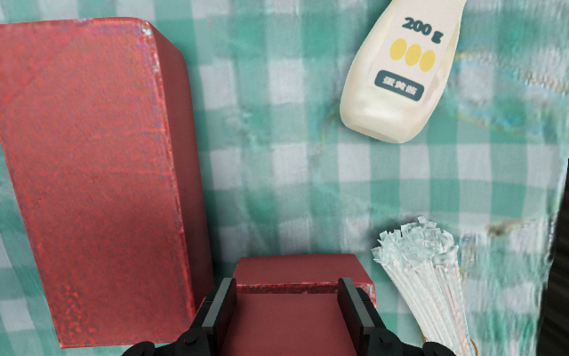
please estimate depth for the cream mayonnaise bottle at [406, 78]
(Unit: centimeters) 14.0 centimeters from the camera.
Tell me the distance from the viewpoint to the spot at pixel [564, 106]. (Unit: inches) Around 7.2 inches.
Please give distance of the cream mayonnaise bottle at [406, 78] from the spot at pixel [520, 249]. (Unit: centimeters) My estimate is 20.9 centimeters.
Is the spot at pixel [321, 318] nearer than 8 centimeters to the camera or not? No.
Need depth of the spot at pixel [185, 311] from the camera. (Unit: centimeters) Depth: 16.3 centimeters.
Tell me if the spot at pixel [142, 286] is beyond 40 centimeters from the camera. No.
